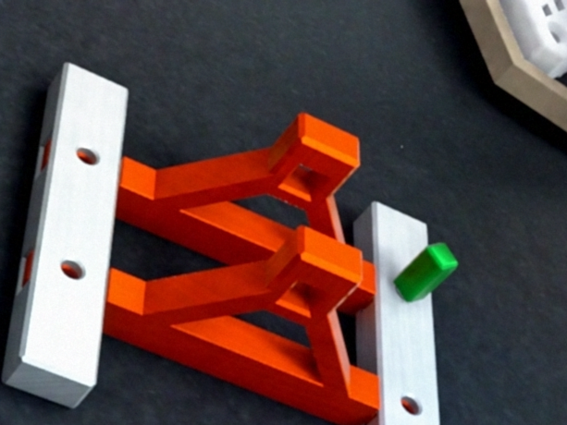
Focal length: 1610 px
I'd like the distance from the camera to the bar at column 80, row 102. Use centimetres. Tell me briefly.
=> That's 39.5cm.
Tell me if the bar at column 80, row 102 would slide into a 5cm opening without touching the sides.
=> yes
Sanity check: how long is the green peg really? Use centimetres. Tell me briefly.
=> About 1.8cm, I think.
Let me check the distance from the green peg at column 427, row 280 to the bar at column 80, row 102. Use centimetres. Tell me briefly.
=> approx 9.8cm
